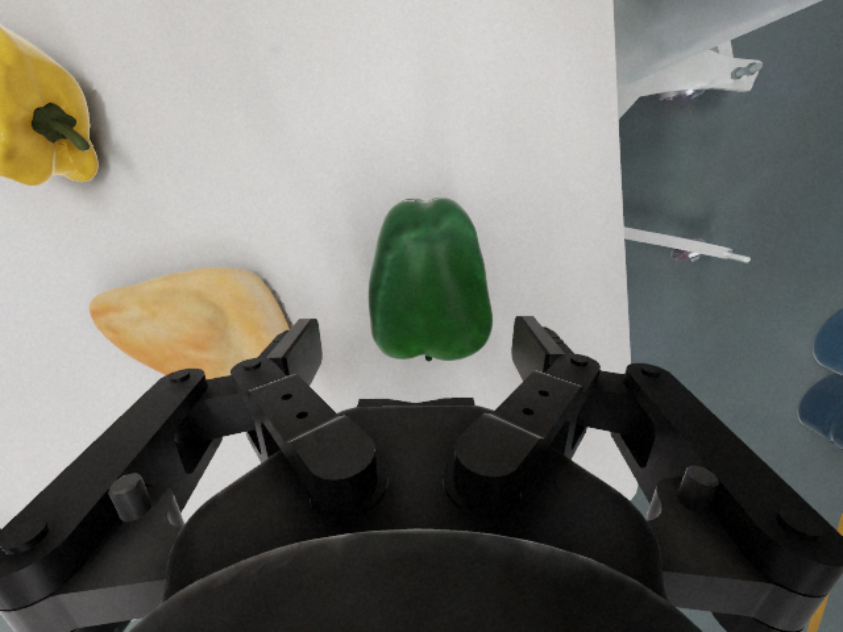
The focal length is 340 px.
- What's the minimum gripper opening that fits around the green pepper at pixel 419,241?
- 6.3 centimeters
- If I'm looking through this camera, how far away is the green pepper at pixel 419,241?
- 17.2 centimeters
